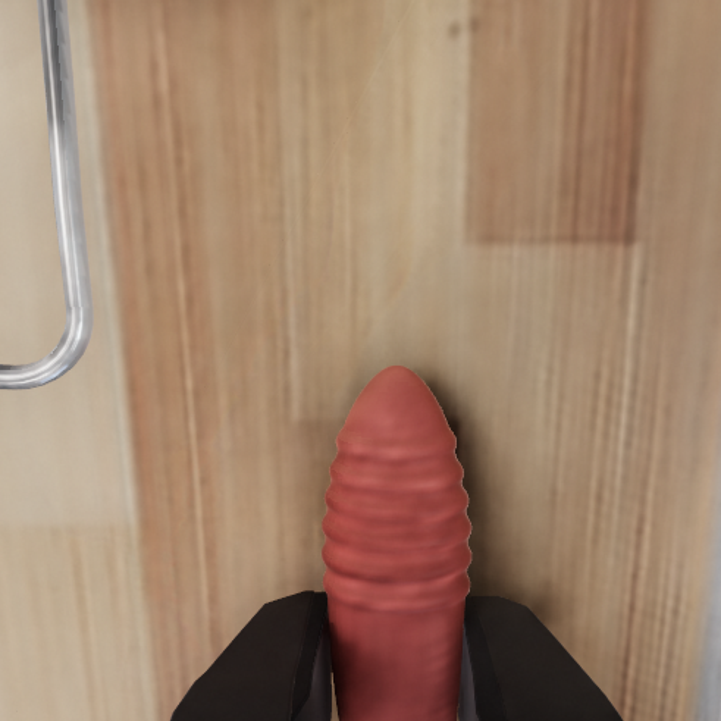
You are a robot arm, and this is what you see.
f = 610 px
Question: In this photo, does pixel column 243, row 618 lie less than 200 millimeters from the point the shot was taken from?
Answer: Yes.

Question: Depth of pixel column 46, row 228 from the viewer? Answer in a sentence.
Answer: By my estimate, pixel column 46, row 228 is 107 millimeters from the camera.

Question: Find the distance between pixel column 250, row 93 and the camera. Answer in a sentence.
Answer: From where the picture was taken, pixel column 250, row 93 is about 102 millimeters away.

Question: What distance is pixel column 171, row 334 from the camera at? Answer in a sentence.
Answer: From the viewpoint of this photo, pixel column 171, row 334 is 109 millimeters away.

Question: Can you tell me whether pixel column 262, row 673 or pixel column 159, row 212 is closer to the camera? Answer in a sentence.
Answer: Between pixel column 159, row 212 and pixel column 262, row 673, the nearer to the camera turns out to be pixel column 262, row 673.

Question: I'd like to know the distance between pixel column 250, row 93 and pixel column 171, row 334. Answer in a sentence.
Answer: Taking depth into account, pixel column 250, row 93 and pixel column 171, row 334 are 42 millimeters apart.

